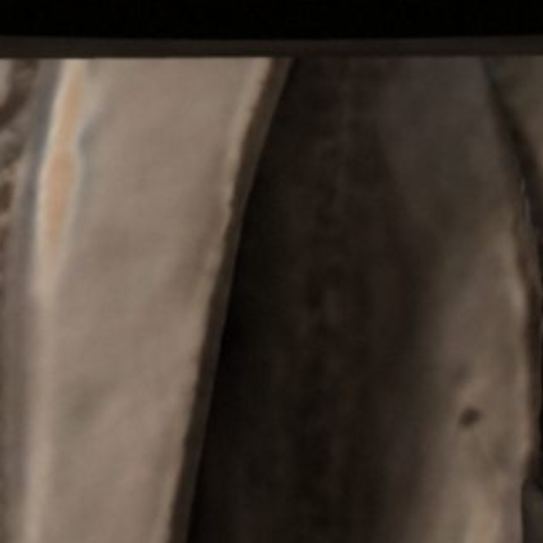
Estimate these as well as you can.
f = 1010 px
Depth comparison of the spot at pixel [32, 110] and the spot at pixel [463, 84]: the farther is the spot at pixel [463, 84].
The spot at pixel [110, 389] has a depth from the camera of 8 cm.
In camera coordinates, the spot at pixel [101, 395] has a depth of 8 cm.
From the viewpoint of this photo, the spot at pixel [14, 118] is 8 cm away.
The z-distance from the camera to the spot at pixel [142, 338] is 8 cm.
In camera coordinates, the spot at pixel [224, 273] has a depth of 8 cm.
